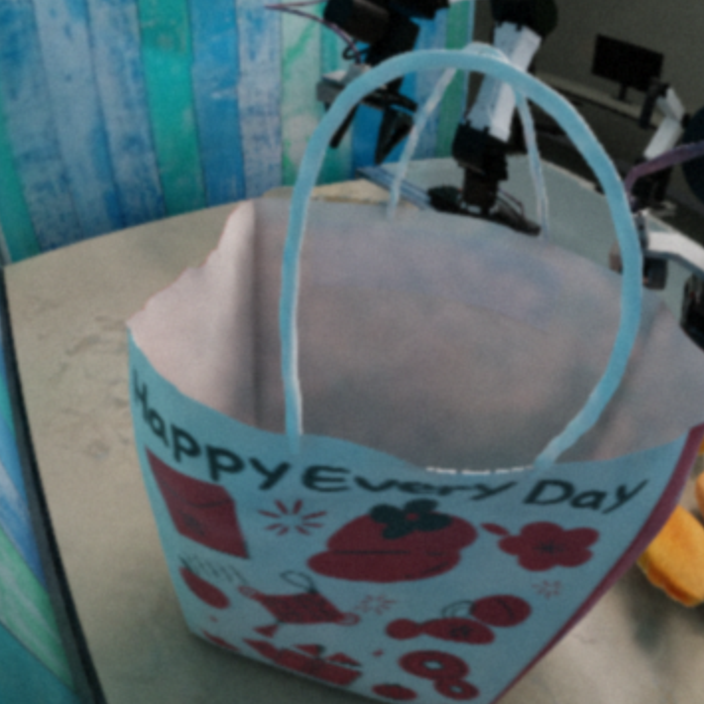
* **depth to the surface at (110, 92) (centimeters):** 74.0
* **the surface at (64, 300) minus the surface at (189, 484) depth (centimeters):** 47.1
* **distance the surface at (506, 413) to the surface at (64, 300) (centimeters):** 58.9
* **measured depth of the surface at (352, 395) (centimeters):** 33.3
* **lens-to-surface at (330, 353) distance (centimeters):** 31.3
